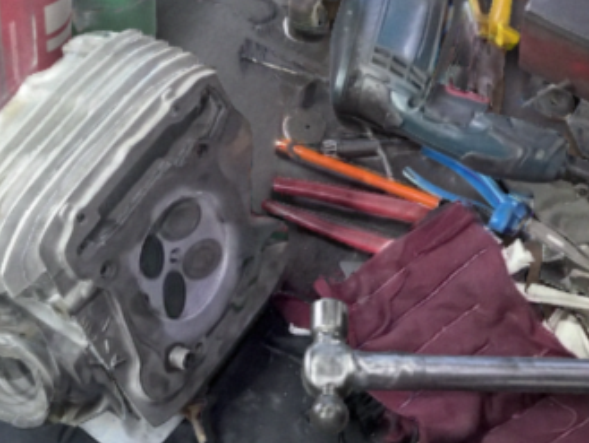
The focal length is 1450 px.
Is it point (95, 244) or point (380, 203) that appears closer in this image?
point (95, 244)

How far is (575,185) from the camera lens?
1070 millimetres

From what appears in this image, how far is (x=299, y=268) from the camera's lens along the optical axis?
1.027m

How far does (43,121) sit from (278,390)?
24.9 cm

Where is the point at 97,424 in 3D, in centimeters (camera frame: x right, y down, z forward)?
(-12.9, 13.2, 94.9)

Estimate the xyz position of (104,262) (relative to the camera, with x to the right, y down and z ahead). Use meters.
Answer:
(-0.110, 0.024, 0.840)

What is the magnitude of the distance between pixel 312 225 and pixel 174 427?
0.590ft

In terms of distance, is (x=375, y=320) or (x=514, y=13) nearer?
(x=375, y=320)

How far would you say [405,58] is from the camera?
3.448ft

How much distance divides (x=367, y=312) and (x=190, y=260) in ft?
0.460

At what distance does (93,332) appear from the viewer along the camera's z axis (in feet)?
2.792

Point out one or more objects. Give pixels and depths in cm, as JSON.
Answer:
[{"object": "teal electric drill", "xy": [391, 45], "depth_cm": 105.6}, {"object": "steel ball peen hammer", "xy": [328, 364], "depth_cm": 93.6}, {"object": "maroon rag", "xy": [455, 425], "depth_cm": 93.9}]

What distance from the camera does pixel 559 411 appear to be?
0.965 meters

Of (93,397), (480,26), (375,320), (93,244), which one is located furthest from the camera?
(480,26)

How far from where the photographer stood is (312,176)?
3.506 feet

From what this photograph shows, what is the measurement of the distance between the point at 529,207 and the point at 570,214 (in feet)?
0.101

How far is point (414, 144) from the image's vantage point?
1.080 m

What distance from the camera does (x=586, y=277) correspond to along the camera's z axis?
1023mm
